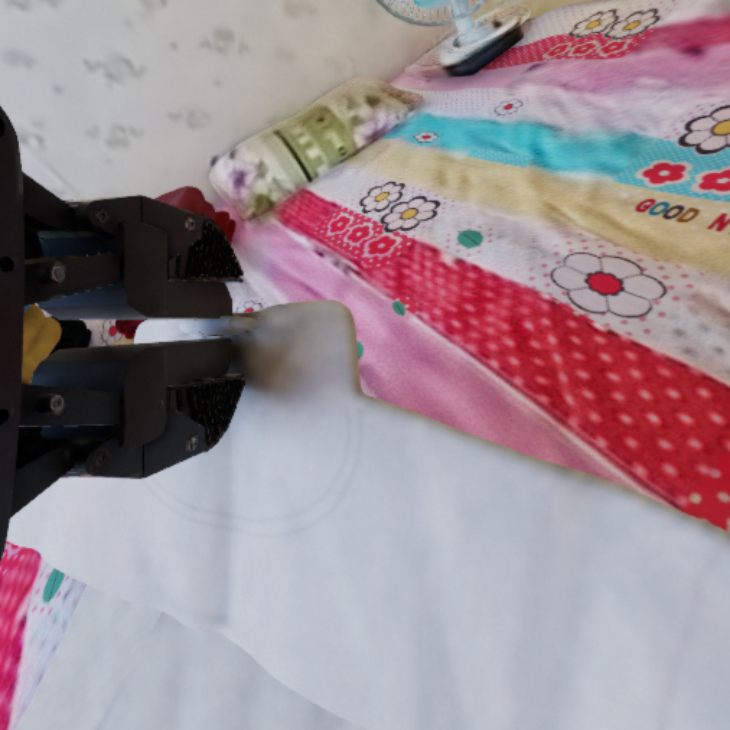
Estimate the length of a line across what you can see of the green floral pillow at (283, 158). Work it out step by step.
Real size: about 48.5 cm
Endpoints: (222, 198), (395, 87)
Apparent size = sqrt((395 - 222)^2 + (198 - 87)^2) = 206 px
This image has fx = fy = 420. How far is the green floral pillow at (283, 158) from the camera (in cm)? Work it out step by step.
Distance = focal length * real size / apparent size = 420 * 48.5 / 206 = 98.9 cm
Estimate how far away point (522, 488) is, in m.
0.118
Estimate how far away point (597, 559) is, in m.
0.109
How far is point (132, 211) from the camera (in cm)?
11.8
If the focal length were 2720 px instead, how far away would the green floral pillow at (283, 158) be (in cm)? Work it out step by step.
Distance = focal length * real size / apparent size = 2720 * 48.5 / 206 = 640.4 cm
